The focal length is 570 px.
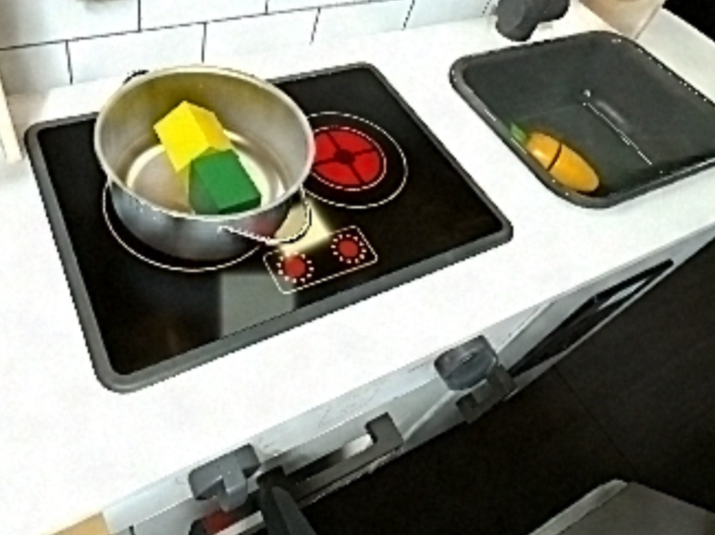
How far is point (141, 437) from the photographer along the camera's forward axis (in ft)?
0.868

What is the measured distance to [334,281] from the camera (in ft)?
1.102

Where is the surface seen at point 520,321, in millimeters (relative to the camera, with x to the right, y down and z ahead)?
(119, 35, 459)

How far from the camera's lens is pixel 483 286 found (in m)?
0.370

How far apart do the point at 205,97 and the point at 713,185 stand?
40.9 cm

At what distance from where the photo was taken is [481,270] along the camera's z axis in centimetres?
37.6

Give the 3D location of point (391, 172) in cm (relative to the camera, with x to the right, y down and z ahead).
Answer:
(2.1, -7.1, 39.8)

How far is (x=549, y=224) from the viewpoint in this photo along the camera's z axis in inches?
16.37

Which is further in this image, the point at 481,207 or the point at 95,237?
the point at 481,207

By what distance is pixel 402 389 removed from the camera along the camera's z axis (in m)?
0.441

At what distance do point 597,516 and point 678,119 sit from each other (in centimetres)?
36.7

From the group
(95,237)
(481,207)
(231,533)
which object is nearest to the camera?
(95,237)

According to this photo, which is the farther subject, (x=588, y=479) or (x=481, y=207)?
(x=588, y=479)

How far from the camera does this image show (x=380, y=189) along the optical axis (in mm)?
386

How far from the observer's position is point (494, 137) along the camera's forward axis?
1.494ft

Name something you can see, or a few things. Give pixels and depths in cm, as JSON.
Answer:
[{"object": "yellow block", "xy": [200, 123], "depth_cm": 32.1}, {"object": "sink", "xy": [608, 82], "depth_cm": 60.7}]

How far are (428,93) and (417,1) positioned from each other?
0.313 feet

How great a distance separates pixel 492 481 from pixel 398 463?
0.142 m
